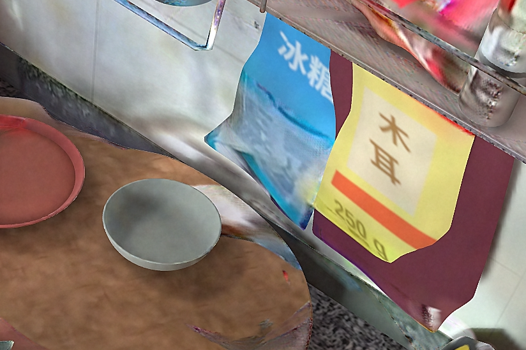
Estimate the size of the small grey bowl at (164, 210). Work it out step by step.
Real size: about 13.1 cm
Edge pixels: (103, 224), (221, 224)
Apparent size = 221 - 103 = 118 px
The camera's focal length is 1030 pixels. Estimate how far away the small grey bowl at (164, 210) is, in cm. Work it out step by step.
Distance = focal length * real size / apparent size = 1030 * 13.1 / 118 = 114.3 cm
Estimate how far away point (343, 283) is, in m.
1.25
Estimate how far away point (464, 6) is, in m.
0.83
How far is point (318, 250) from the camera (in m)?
1.24
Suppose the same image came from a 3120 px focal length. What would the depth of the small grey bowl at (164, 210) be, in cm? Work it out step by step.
Distance = focal length * real size / apparent size = 3120 * 13.1 / 118 = 346.4 cm
